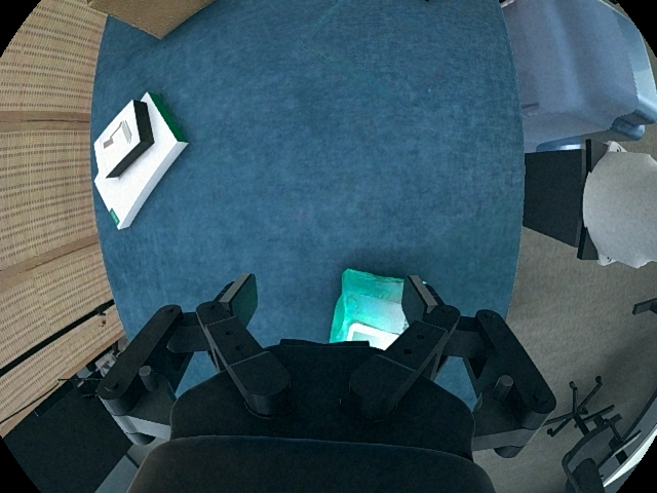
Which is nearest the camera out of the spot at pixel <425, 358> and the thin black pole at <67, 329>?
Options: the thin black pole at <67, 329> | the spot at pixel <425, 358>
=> the spot at pixel <425, 358>
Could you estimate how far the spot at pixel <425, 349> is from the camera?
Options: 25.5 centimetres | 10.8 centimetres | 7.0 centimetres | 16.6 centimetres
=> 7.0 centimetres
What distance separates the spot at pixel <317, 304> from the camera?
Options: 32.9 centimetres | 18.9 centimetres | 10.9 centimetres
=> 32.9 centimetres
